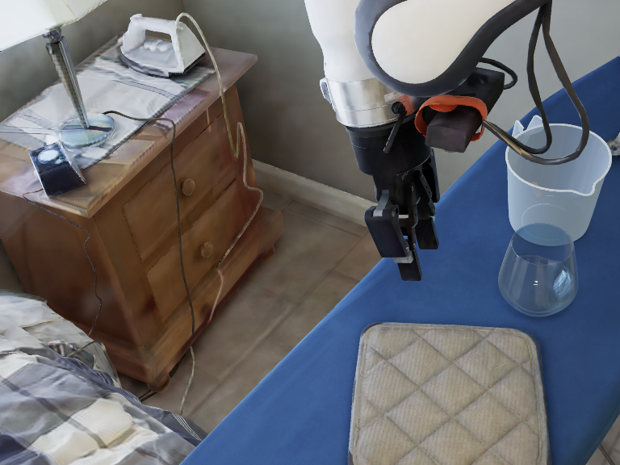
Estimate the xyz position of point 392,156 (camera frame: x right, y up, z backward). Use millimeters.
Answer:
(78, 72, -782)

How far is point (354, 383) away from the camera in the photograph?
96.9cm

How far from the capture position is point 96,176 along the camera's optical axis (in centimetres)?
176.8

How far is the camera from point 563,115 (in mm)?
1300

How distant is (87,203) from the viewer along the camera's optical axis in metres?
1.699

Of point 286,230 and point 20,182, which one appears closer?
point 20,182

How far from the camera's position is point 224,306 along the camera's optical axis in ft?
7.788

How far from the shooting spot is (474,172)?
4.025 feet

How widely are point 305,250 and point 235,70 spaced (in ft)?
2.199

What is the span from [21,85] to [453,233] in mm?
1374

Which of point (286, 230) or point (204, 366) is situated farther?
point (286, 230)

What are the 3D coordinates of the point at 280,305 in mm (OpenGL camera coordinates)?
(-83, -206, -2347)

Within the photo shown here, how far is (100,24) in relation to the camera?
2227mm

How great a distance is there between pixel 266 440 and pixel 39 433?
44.7cm

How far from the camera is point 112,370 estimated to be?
1.587 m

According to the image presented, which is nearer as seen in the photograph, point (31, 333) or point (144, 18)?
point (31, 333)

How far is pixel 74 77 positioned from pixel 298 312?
2.944 feet
